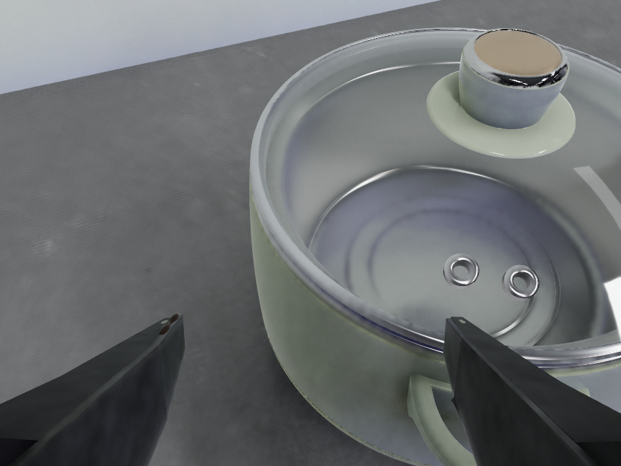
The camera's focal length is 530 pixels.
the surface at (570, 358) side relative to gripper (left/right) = right
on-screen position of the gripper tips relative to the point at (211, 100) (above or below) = below
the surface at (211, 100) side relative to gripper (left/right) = left
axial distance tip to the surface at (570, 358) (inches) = 1.6
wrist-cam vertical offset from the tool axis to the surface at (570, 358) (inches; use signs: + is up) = -1.4
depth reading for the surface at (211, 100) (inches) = 20.8
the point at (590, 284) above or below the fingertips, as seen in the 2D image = above
